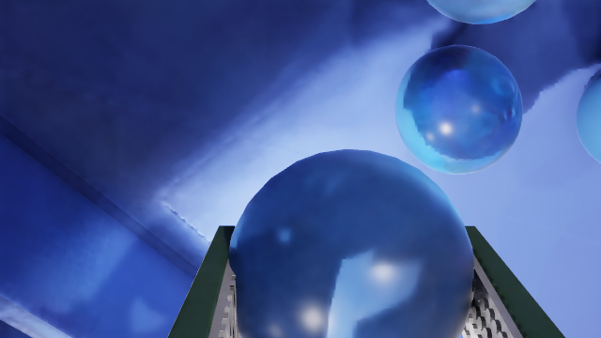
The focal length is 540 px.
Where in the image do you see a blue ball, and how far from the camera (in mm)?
(479, 119), 250 mm

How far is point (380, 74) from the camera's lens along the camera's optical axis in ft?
1.001

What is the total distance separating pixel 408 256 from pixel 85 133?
260 millimetres

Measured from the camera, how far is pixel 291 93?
0.311 metres

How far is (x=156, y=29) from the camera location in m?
0.284

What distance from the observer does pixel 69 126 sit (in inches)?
12.62

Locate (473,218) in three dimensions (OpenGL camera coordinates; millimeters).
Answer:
(122, -35, -378)

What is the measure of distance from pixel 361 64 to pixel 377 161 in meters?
0.177

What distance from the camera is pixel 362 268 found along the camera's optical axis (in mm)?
115

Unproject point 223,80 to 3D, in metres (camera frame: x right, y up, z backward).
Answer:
(-0.043, 0.050, -0.304)

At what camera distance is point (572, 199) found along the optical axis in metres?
0.370

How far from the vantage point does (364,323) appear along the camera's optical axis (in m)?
0.115

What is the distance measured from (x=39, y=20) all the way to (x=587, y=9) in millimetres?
287

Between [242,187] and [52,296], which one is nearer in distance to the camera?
[52,296]

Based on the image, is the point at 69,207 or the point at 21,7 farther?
the point at 69,207

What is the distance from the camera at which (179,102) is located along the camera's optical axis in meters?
0.313

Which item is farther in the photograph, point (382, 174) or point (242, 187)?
point (242, 187)

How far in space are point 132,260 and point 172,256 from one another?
0.123 ft
